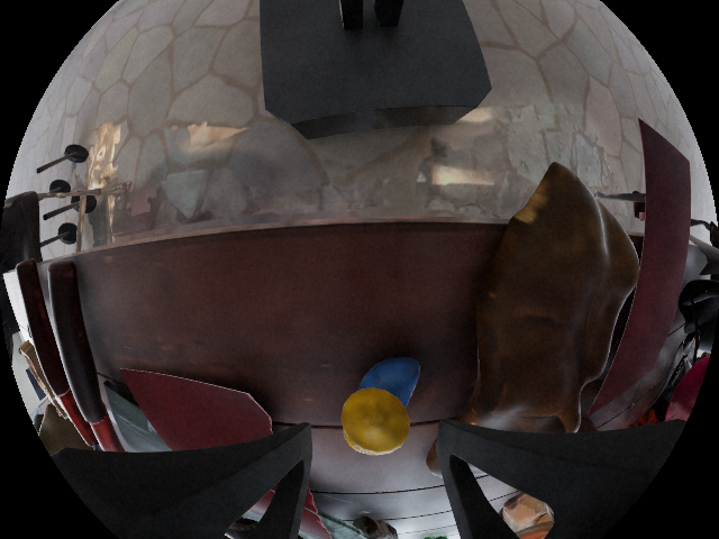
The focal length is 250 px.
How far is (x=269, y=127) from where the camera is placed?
74.5 cm

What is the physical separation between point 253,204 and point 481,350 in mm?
909

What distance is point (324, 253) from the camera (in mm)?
90

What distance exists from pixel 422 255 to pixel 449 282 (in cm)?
1.6

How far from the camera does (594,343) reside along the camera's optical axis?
87 mm

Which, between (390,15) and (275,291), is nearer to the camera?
(275,291)

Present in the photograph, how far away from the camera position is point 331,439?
0.410 feet

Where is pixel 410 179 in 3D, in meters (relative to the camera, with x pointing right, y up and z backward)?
(0.173, 0.307, -0.795)

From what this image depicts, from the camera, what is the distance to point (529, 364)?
7.9 cm

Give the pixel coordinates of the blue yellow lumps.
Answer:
[370,422]

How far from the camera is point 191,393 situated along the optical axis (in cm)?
11.1

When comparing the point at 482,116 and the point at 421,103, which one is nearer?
the point at 421,103

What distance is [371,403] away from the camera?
0.06 meters

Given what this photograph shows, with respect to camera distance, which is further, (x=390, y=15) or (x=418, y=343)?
(x=390, y=15)

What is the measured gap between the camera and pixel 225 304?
9.7cm

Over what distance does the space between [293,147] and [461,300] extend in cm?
84.3

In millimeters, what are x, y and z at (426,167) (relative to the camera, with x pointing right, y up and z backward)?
(228, 347, -781)

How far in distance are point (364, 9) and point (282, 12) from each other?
0.762 feet
